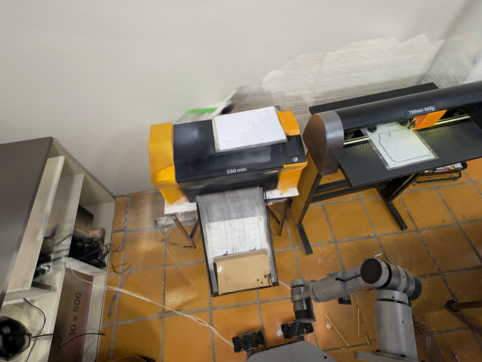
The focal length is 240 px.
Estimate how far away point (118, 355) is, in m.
1.51
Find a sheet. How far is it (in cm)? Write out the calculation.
Position in the image: (236, 137)
Edge pixels: (213, 136), (285, 124)
Span in the image = sqrt((285 - 213)**2 + (136 - 124)**2) = 73 px
Physical span ~ 33.5 cm
Depth = focal length * physical span / span in the image = 240 * 33.5 / 73 = 110.1 cm
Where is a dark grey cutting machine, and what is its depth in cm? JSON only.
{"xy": [330, 123], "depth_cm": 99.5}
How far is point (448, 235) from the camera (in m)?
1.81
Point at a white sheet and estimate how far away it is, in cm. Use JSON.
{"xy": [384, 158], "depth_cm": 107.9}
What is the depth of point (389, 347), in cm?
56.2
